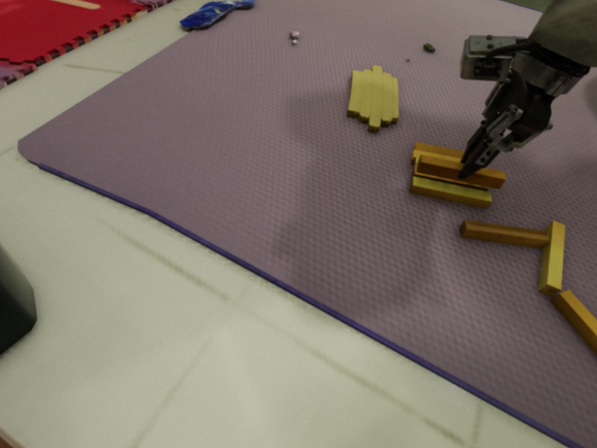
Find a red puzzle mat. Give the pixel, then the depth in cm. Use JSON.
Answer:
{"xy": [31, 10], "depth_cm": 70.2}

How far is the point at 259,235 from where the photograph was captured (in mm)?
431

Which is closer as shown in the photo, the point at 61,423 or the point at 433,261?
the point at 61,423

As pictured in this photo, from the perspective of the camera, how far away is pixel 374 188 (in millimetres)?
494

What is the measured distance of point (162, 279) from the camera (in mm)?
393

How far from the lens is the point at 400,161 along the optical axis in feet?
1.745

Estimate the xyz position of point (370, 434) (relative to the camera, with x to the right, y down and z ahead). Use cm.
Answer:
(6.1, 17.7, 31.7)

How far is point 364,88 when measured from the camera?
2.033 feet

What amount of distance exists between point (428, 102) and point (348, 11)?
349mm

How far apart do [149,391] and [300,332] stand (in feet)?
0.461

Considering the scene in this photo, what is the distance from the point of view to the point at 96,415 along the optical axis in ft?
1.022

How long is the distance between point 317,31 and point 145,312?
2.103 feet

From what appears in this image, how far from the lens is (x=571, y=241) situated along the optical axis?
18.27 inches

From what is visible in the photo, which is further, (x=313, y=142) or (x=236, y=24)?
(x=236, y=24)

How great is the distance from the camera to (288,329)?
0.369 m

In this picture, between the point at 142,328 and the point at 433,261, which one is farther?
the point at 433,261

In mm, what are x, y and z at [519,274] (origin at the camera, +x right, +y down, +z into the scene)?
(253, 58, 426)

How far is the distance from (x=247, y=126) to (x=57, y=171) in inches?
9.71
